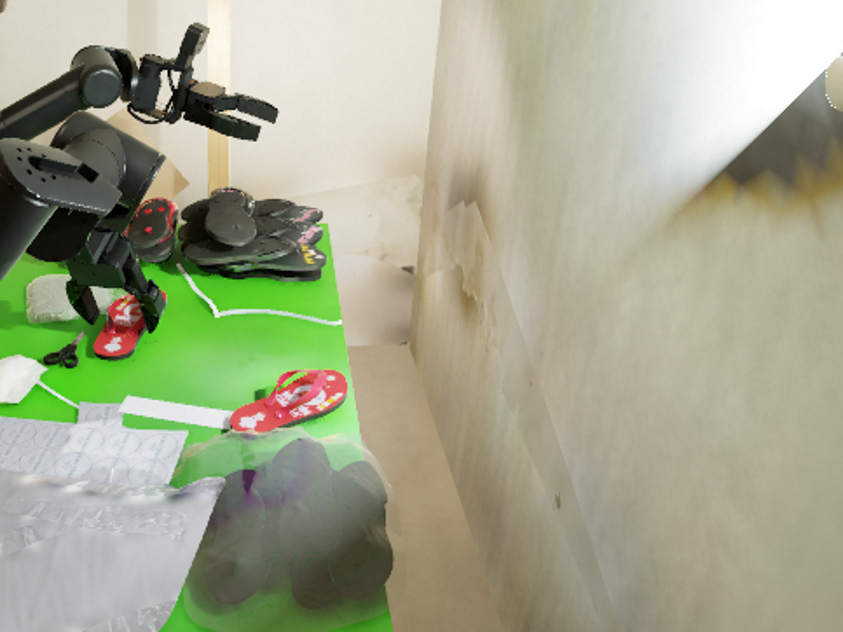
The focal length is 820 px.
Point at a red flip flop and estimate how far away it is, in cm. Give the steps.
Pixel: (328, 386)
Opposite edges: (230, 417), (347, 381)
Apparent size = √((347 − 230)² + (417 − 381)²) = 122 px
Actual size ≈ 16.4 cm
Depth = focal length × actual size ÷ apparent size = 820 × 16.4 ÷ 122 = 110.2 cm
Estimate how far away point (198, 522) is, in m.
0.808
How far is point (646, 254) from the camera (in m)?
1.114
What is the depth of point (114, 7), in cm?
202.8
